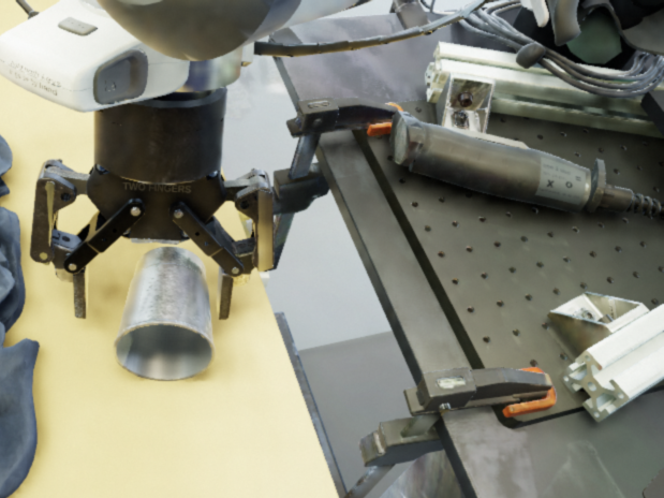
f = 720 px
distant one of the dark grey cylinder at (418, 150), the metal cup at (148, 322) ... The dark grey cylinder
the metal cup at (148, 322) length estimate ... 89 mm
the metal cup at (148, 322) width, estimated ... 55 mm
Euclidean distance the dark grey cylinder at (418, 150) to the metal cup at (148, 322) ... 275 mm
